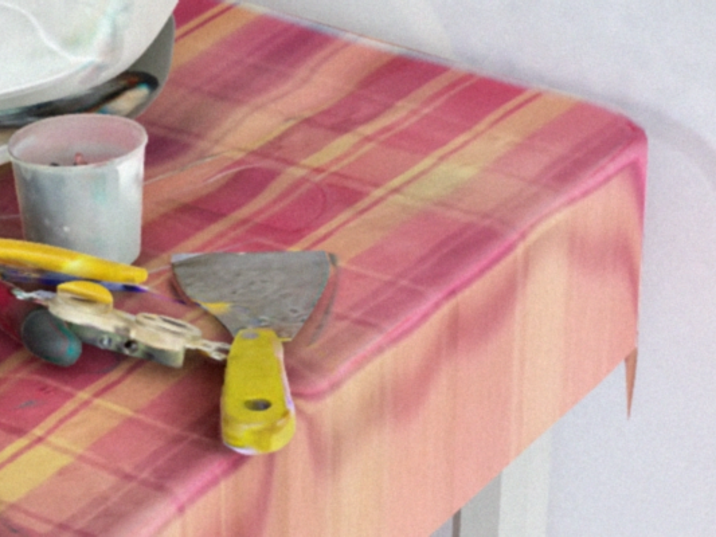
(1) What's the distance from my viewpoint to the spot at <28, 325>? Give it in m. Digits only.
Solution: 1.36
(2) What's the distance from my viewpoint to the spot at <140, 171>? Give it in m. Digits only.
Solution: 1.44
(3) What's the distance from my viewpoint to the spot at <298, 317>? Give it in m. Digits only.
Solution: 1.40
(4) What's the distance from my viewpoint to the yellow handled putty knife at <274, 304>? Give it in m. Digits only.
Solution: 1.42
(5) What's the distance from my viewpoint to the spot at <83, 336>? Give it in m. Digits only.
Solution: 1.36
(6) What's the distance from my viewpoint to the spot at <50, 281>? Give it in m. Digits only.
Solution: 1.43
